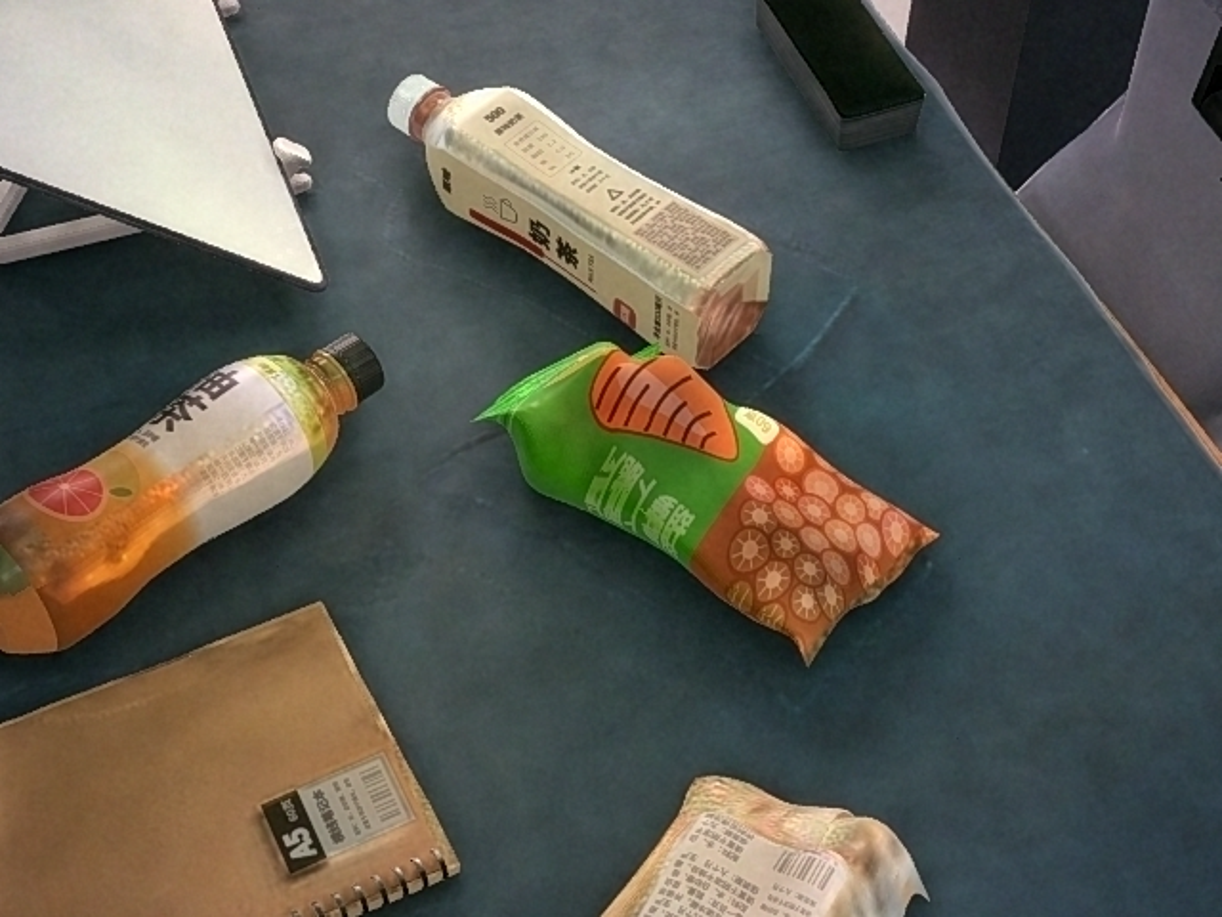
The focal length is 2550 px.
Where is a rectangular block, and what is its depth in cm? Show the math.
Location: (881, 106)
Edge pixels: (799, 89), (884, 34)
Size in pixels = √((884 − 799)² + (89 − 34)²) = 101 px
Actual size ≈ 5.3 cm
Depth = focal length × actual size ÷ size in pixels = 2550 × 5.3 ÷ 101 = 133.8 cm
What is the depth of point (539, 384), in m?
1.186
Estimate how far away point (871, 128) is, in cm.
132.8
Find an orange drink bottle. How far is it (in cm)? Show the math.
Location: (71, 564)
Edge pixels: (125, 439), (196, 546)
Size in pixels = √((196 − 125)² + (546 − 439)²) = 128 px
Actual size ≈ 5.7 cm
Depth = focal length × actual size ÷ size in pixels = 2550 × 5.7 ÷ 128 = 113.6 cm
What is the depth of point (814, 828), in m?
1.043
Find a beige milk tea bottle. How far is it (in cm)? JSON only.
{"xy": [678, 272], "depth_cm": 119.8}
